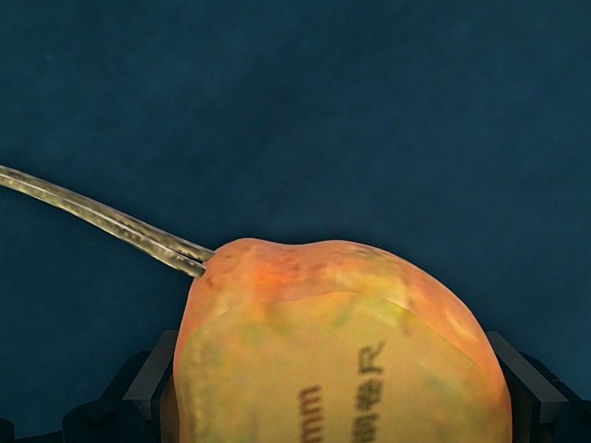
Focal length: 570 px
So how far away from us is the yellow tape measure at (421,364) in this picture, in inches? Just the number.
4.0
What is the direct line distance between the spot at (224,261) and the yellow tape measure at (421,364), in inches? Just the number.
1.7
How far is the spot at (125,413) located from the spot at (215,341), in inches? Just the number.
0.7
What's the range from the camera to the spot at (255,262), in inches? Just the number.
4.4
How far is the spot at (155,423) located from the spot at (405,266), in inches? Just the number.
2.2
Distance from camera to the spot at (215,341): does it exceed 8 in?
No.
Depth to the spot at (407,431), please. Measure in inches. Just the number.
4.1
